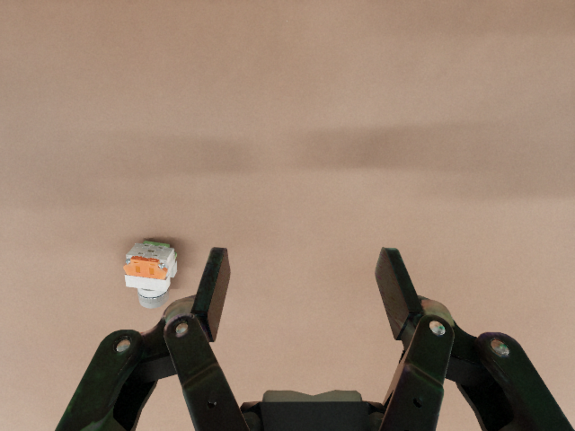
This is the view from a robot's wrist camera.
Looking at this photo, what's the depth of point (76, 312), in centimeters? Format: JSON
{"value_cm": 31.3}
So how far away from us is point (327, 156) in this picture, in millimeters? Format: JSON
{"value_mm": 225}
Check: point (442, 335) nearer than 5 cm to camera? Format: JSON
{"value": false}
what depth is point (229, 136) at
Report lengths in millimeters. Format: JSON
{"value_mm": 217}
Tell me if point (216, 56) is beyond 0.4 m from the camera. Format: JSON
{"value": false}
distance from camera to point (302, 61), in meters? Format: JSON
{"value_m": 0.192}
